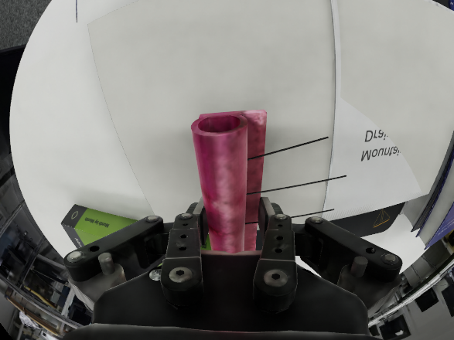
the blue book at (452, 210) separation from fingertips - 13in
